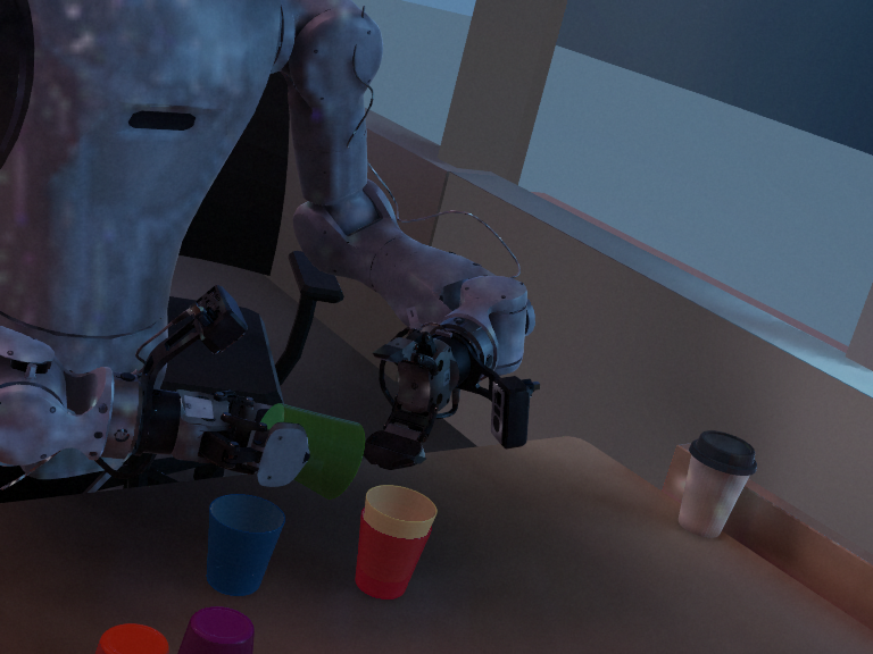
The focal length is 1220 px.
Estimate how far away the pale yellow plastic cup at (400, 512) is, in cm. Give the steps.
True size ≈ 7.5 cm
Endpoints: (365, 500), (432, 523)
Size in the image = √((432 − 365)² + (523 − 500)²) = 71 px
Depth = focal length × true size ÷ size in the image = 1220 × 7.5 ÷ 71 = 128.9 cm
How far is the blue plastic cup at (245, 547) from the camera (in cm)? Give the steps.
True size ≈ 10.3 cm
Endpoints: (243, 595), (248, 495)
Size in the image = √((248 − 243)² + (595 − 495)²) = 100 px
Depth = focal length × true size ÷ size in the image = 1220 × 10.3 ÷ 100 = 125.7 cm
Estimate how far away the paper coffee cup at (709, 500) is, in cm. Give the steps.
True size ≈ 6.5 cm
Endpoints: (684, 491), (731, 508)
Size in the image = √((731 − 684)² + (508 − 491)²) = 50 px
Depth = focal length × true size ÷ size in the image = 1220 × 6.5 ÷ 50 = 158.6 cm
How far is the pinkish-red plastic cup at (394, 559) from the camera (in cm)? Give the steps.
True size ≈ 6.4 cm
Endpoints: (358, 549), (416, 565)
Size in the image = √((416 − 358)² + (565 − 549)²) = 60 px
Depth = focal length × true size ÷ size in the image = 1220 × 6.4 ÷ 60 = 130.1 cm
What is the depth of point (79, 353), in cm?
132.7
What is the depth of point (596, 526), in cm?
159.1
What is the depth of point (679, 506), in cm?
171.2
